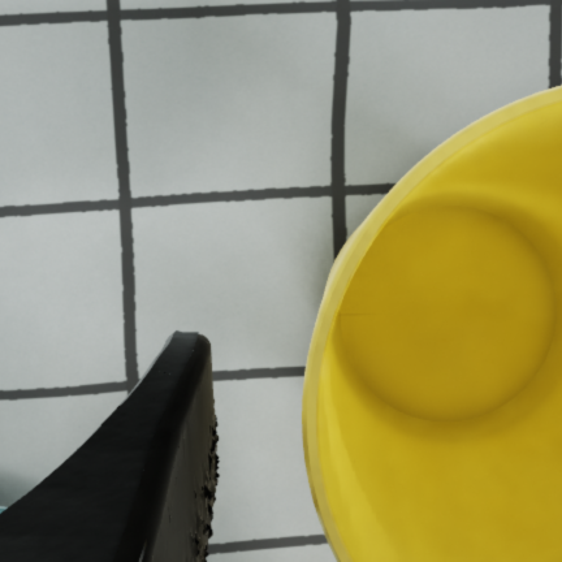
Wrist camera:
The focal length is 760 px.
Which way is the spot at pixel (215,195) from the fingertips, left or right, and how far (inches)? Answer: Left by 2.0 in.
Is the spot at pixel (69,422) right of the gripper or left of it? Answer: Left.
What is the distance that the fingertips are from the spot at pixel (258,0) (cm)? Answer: 9.7 cm.
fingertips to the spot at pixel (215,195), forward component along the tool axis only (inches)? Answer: 2.4 in.
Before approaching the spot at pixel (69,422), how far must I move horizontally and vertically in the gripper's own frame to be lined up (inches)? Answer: Left by 3.3 in and down by 1.6 in.
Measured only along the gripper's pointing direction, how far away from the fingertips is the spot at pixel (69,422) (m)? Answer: 0.041 m.
